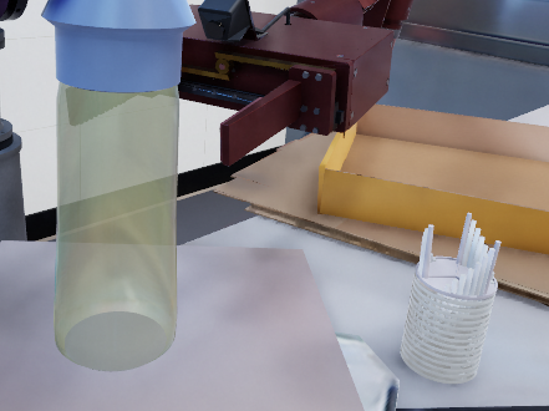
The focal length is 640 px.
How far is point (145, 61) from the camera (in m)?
0.288
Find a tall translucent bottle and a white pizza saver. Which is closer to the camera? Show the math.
Tall translucent bottle: pixel (93, 298), depth ≈ 31.9 cm
White pizza saver: pixel (436, 279), depth ≈ 35.9 cm
Comparison: 31.9 < 35.9
Closer to the camera: tall translucent bottle
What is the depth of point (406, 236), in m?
0.514
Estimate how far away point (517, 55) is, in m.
1.917
